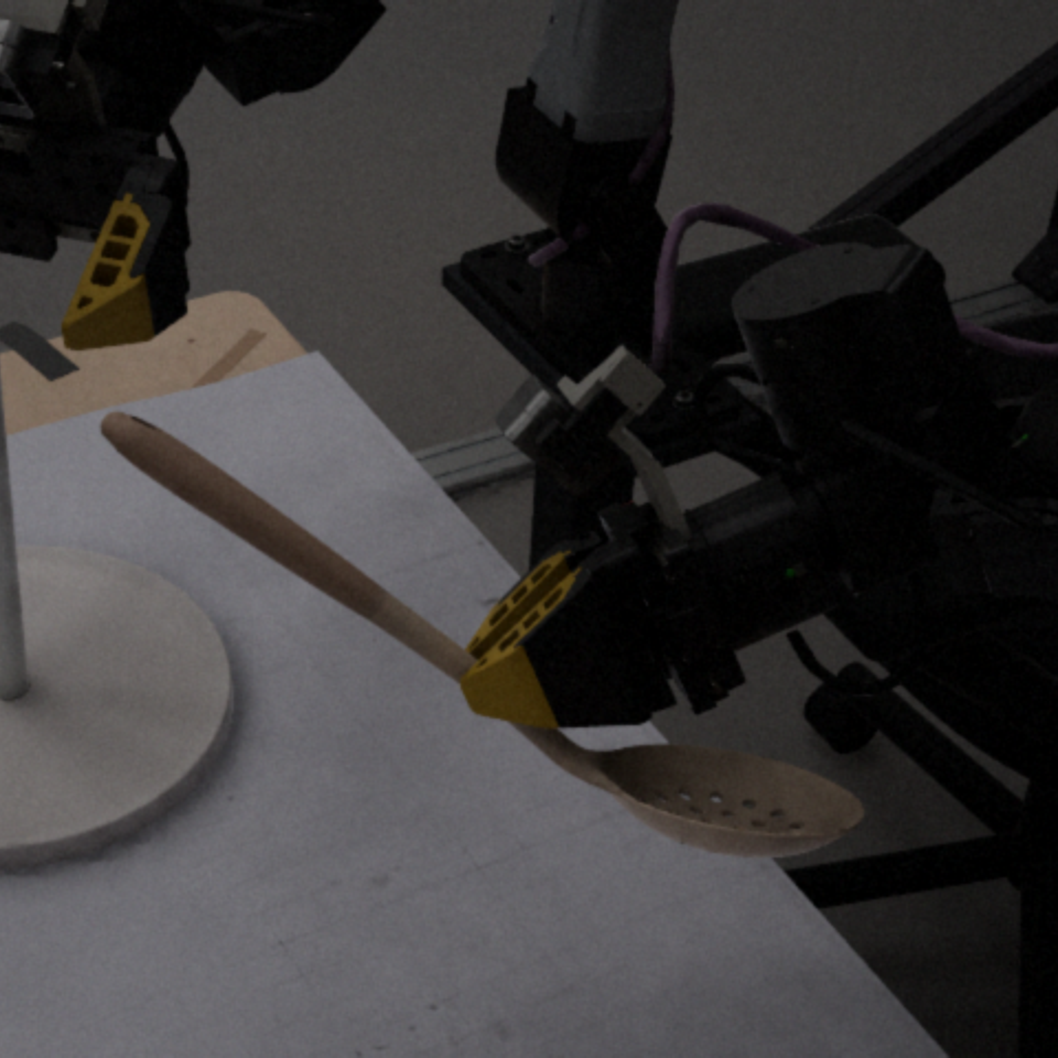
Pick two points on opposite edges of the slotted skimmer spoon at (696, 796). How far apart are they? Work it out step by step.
Physical span ≈ 11.5 cm
Endpoints: (564, 770), (854, 828)
Span in pixels = √((854 − 564)² + (828 − 770)²) = 296 px
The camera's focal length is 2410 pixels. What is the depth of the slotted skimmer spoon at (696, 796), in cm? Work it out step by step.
Distance = focal length × physical span / span in pixels = 2410 × 11.5 / 296 = 93.6 cm
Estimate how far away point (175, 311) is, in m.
1.03
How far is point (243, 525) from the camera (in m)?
0.91
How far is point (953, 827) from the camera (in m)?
2.05
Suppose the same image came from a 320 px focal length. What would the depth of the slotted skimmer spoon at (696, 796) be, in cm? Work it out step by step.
Distance = focal length × physical span / span in pixels = 320 × 11.5 / 296 = 12.4 cm
